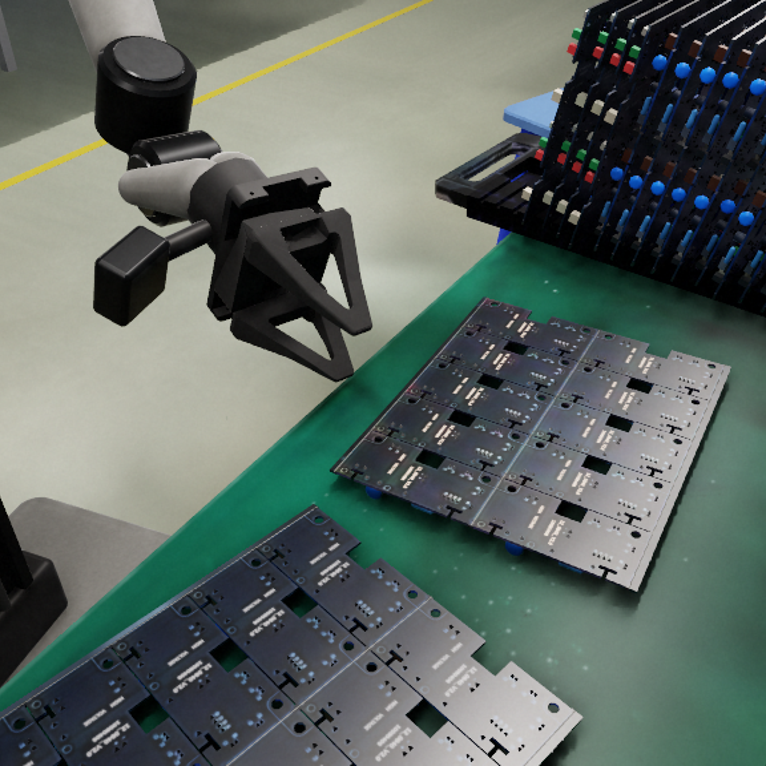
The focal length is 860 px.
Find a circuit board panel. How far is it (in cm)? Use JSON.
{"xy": [604, 510], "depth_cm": 44.3}
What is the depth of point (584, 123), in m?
0.615
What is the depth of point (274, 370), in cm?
175.9
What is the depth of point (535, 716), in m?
0.352
